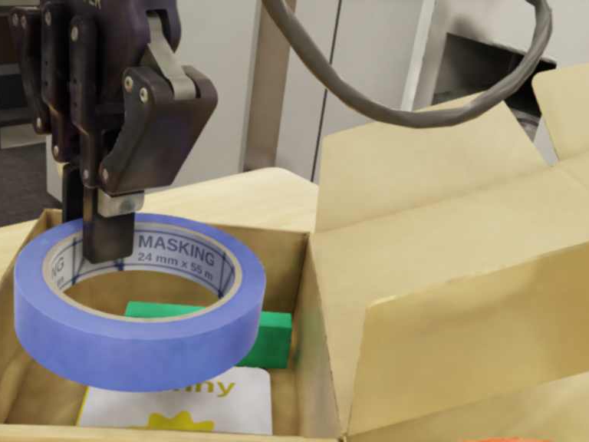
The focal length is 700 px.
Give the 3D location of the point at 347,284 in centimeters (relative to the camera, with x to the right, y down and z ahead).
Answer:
(2.6, 3.1, 34.2)

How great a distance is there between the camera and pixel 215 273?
0.33 m

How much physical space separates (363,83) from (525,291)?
111.1 centimetres

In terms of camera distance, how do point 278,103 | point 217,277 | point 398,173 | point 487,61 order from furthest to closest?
point 278,103 > point 487,61 > point 398,173 > point 217,277

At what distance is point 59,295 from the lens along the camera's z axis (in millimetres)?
269

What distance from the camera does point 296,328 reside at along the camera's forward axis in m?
0.40

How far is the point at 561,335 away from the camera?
23.2cm

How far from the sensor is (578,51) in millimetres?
951

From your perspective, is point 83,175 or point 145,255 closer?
point 83,175

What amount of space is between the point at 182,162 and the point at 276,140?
4.053 feet

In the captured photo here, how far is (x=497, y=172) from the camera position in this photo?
0.40 meters

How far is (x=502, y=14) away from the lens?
40.04 inches

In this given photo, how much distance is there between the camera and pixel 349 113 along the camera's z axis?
1333mm

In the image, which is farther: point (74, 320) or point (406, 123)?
point (74, 320)

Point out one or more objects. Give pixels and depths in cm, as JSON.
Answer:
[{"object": "blue masking tape", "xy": [202, 257], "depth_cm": 33.2}]

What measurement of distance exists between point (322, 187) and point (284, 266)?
0.05 m

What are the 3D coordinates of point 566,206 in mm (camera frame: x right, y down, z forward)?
(137, -7, 348)

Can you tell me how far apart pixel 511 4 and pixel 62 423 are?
2.921 feet
